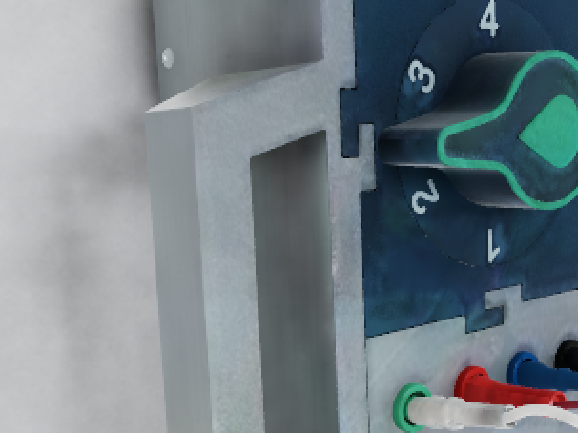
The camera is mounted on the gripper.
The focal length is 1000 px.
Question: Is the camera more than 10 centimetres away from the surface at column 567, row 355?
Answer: Yes.

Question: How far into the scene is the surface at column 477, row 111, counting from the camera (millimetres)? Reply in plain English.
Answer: The range from the camera to the surface at column 477, row 111 is 250 millimetres.

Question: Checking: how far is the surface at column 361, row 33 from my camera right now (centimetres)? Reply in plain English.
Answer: In this image, the depth of the surface at column 361, row 33 is roughly 24.7 centimetres.

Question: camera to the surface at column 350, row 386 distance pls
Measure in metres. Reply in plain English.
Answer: In this image, the depth of the surface at column 350, row 386 is roughly 0.249 metres.

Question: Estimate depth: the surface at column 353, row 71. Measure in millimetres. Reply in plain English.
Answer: The surface at column 353, row 71 appears at a camera distance of 245 millimetres.

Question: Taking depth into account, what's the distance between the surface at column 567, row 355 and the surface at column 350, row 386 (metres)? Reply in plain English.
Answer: The distance from the surface at column 567, row 355 to the surface at column 350, row 386 is 0.087 metres.

